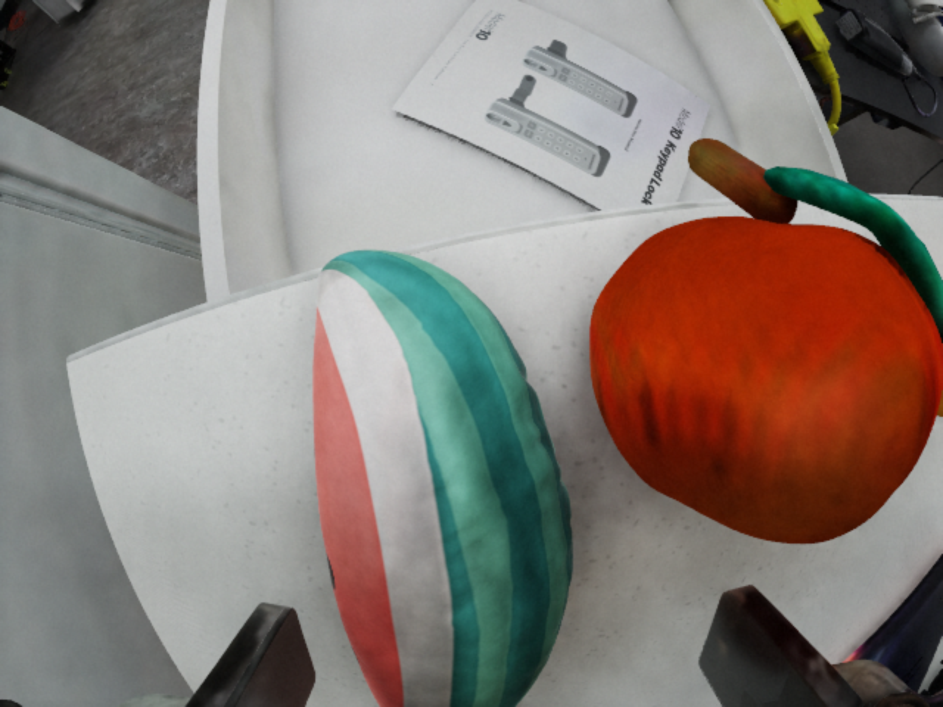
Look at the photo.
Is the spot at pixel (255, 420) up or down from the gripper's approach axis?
up

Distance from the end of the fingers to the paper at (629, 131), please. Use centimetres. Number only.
31.2

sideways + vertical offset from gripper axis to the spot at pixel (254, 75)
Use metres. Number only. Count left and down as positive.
[0.159, -0.230]

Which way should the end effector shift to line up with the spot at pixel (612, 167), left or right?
right

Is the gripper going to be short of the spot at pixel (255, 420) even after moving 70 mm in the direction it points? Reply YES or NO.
NO

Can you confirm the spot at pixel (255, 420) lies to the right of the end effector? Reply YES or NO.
NO

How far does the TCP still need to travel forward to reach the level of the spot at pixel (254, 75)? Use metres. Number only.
0.169

